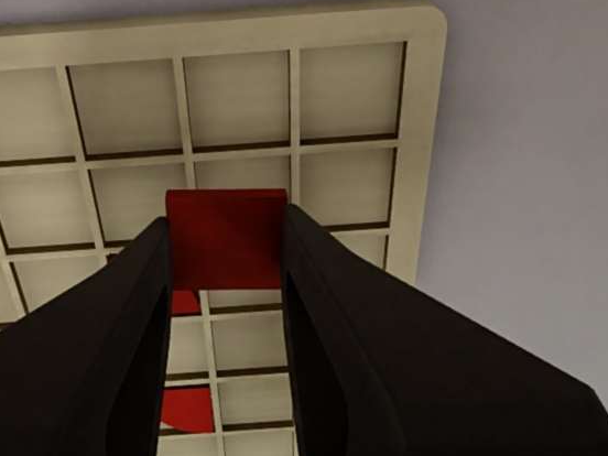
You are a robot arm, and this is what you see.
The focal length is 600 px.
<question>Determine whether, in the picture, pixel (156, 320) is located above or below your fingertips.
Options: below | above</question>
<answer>below</answer>
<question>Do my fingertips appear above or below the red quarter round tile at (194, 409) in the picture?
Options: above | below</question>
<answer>above</answer>
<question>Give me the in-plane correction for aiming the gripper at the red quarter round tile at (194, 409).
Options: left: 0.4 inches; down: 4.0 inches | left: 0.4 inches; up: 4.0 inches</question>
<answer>left: 0.4 inches; down: 4.0 inches</answer>
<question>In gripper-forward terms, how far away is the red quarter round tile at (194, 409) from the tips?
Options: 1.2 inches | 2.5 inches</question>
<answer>1.2 inches</answer>
